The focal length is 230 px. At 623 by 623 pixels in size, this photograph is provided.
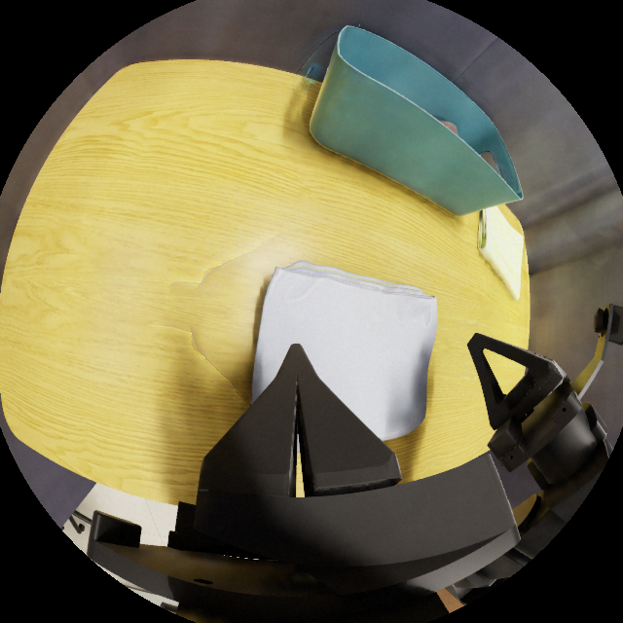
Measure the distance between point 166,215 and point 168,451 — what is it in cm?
22.3

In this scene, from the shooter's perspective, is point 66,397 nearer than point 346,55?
Yes

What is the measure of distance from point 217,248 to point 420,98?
0.398 metres

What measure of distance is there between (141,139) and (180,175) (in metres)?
0.088

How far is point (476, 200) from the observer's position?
0.227 m

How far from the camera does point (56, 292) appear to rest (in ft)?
0.412

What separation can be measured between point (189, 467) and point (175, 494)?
0.156ft

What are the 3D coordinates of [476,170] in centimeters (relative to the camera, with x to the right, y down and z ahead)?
(18.5, -15.7, 17.4)

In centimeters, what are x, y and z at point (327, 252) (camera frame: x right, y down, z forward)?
(1.6, -5.8, 22.0)

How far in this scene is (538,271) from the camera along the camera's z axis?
15.77 inches

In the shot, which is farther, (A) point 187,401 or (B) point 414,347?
(B) point 414,347

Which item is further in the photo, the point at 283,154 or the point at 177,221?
the point at 283,154

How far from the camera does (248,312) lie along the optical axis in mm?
194

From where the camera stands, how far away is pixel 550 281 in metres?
0.360

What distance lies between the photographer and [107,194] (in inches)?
5.74

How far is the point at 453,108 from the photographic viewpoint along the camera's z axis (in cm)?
22.3

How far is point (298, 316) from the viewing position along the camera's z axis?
0.582 ft
